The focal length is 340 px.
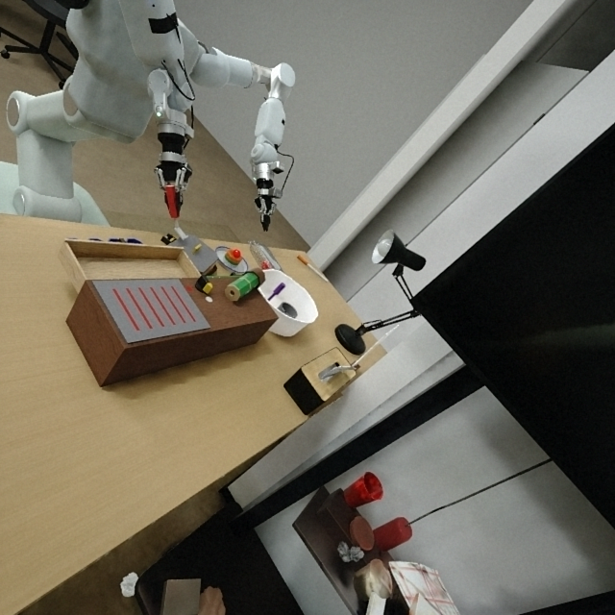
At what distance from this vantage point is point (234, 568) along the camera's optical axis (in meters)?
1.14

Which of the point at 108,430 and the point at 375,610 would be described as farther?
the point at 375,610

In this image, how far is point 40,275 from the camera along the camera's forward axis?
66.0cm

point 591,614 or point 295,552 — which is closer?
point 591,614

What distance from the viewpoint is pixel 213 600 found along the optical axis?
1032 mm

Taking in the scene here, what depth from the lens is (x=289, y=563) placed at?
122.2cm

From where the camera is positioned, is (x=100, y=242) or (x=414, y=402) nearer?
(x=100, y=242)

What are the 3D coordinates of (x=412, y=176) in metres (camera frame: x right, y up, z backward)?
(0.638, 0.795, -2.057)

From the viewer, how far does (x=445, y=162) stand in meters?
1.87

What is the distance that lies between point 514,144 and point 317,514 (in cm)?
172.2

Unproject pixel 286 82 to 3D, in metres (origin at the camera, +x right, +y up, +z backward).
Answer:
(-0.082, 0.895, -1.348)

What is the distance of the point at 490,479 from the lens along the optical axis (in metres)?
0.86

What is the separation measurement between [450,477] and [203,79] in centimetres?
146.9

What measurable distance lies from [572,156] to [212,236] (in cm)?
229.8

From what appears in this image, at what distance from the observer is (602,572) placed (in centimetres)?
75.4

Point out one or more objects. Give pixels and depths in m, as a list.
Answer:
- black desk lamp [403, 257]: 1.085 m
- green octagonal cylinder [238, 287]: 0.795 m
- tissue box [332, 382]: 0.914 m
- clear plastic tray [266, 255]: 1.272 m

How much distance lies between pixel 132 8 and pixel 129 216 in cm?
170.2

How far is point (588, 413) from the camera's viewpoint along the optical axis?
0.56 meters
